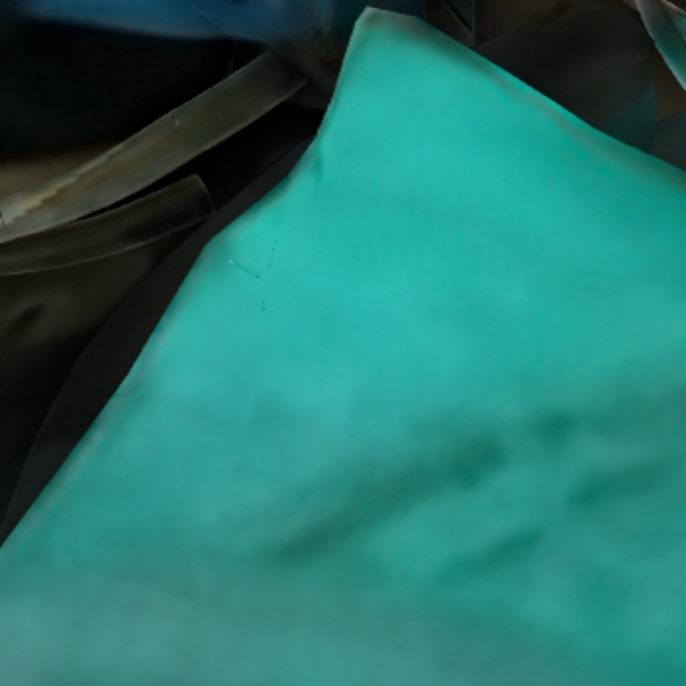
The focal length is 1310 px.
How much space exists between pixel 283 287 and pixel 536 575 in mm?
42

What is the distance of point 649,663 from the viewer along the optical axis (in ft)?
0.431

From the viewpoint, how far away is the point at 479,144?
0.141 metres

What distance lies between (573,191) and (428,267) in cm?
1.8

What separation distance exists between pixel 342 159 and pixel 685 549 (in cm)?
5.6

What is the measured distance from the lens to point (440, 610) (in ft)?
0.457

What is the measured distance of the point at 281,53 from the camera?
28.9 cm

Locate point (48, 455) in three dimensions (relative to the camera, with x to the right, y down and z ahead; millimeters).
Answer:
(-55, 21, 246)

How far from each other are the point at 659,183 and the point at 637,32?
0.349 feet

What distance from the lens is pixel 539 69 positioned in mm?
241

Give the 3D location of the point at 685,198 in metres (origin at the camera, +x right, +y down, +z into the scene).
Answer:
(0.036, -0.015, 0.136)

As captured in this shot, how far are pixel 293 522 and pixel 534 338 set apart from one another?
0.034m

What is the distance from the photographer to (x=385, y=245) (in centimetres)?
14.4

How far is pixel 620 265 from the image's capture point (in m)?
0.136

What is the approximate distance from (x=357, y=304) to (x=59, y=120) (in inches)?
5.96

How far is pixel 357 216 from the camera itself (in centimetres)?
14.5

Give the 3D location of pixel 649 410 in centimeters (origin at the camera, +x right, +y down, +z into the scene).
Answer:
(3.2, 0.7, 13.6)

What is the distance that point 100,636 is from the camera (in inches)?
5.66
